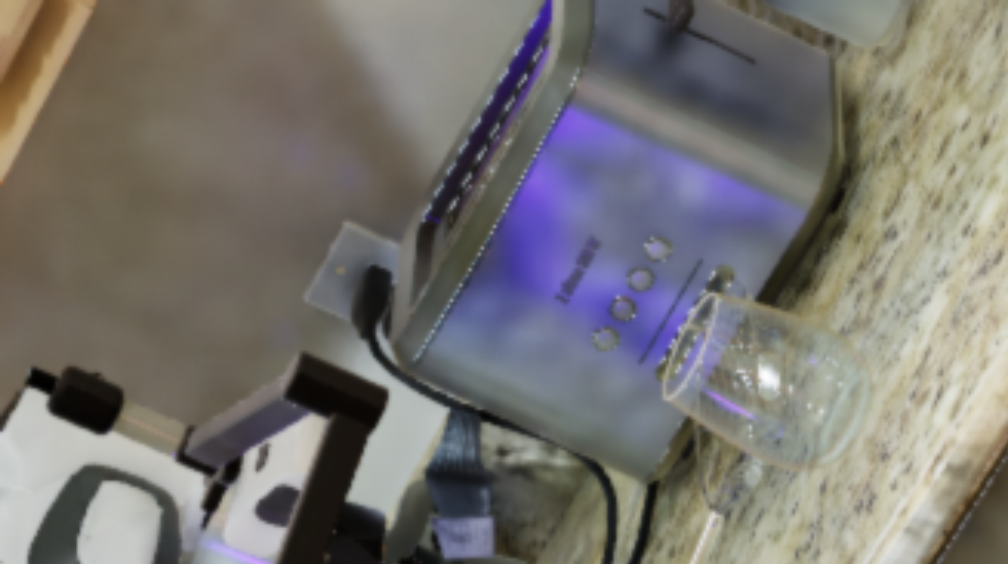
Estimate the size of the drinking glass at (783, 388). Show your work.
Actual span ≈ 12.1 cm
Opposite edges: (678, 336), (862, 428)
Span in the image = √((862 − 678)² + (428 − 336)²) = 206 px
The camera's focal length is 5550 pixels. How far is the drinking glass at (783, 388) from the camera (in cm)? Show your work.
Depth = focal length × actual span ÷ span in the image = 5550 × 12.1 ÷ 206 = 326.0 cm
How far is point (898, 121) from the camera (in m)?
3.325
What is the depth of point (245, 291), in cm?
364.6
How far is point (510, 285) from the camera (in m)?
3.365
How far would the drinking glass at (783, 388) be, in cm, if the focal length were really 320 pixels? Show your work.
Depth = focal length × actual span ÷ span in the image = 320 × 12.1 ÷ 206 = 18.8 cm
